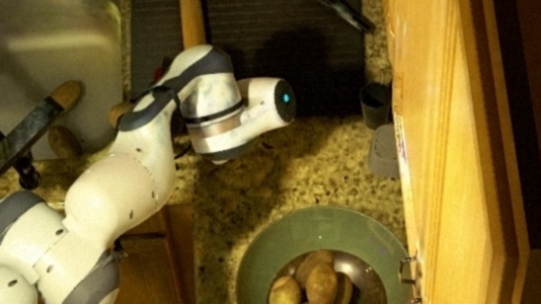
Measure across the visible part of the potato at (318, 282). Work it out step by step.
Actual size ≈ 4.9 cm
Edges: (307, 282), (337, 282)
Size in the image = 337 - 307 = 30 px
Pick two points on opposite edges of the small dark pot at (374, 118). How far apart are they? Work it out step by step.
Actual size ≈ 4.9 cm
Edges: (361, 105), (390, 105)
Size in the image = 390 - 361 = 29 px
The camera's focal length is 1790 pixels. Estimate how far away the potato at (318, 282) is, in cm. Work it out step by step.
Depth = focal length · actual size / size in the image = 1790 · 4.9 / 30 = 292.4 cm
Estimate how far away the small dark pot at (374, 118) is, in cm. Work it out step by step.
Depth = focal length · actual size / size in the image = 1790 · 4.9 / 29 = 302.4 cm
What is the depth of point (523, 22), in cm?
190.0
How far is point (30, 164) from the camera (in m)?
2.798
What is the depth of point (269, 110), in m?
2.810
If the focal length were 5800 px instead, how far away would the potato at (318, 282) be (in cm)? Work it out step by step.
Depth = focal length · actual size / size in the image = 5800 · 4.9 / 30 = 947.3 cm
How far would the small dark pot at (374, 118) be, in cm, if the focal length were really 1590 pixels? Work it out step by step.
Depth = focal length · actual size / size in the image = 1590 · 4.9 / 29 = 268.7 cm
